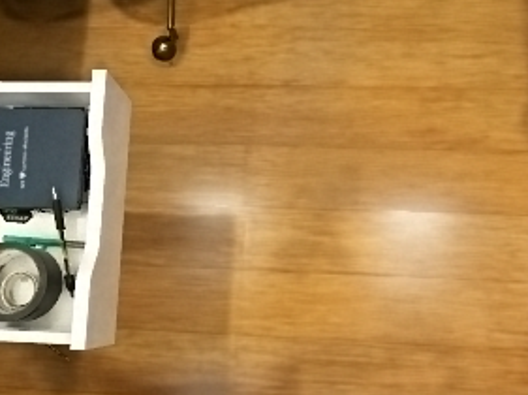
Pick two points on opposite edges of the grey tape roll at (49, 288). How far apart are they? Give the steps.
True size ≈ 9.5 cm
Edges: (16, 243), (16, 321)
Size in the image = 321 - 243 = 78 px
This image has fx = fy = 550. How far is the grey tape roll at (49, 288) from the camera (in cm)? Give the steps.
Depth = focal length * true size / size in the image = 550 * 9.5 / 78 = 67.0 cm
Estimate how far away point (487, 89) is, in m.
1.207
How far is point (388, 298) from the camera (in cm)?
116.4
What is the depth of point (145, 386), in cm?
118.5
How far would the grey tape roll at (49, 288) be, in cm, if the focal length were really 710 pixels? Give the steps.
Depth = focal length * true size / size in the image = 710 * 9.5 / 78 = 86.5 cm
